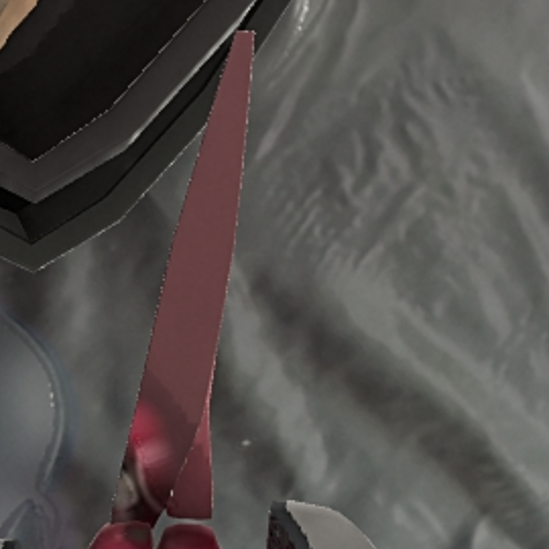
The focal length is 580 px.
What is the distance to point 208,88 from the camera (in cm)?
21.5

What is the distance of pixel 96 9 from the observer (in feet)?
0.636

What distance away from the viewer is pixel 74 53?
194 mm

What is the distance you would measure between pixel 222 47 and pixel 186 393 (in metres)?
0.151

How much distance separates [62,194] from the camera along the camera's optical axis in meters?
0.220

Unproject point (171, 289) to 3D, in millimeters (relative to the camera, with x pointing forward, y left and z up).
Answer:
(111, 20, -4)

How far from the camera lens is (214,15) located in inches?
6.96

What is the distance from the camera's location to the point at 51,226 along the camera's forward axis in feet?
0.638

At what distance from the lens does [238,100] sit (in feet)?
0.382

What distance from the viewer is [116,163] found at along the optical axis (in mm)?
215

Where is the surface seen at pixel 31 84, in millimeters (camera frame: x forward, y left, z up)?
(192, 77, 56)

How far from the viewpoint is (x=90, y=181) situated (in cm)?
21.7

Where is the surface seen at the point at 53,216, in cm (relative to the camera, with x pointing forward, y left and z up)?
(20.3, 7.7, 1.8)
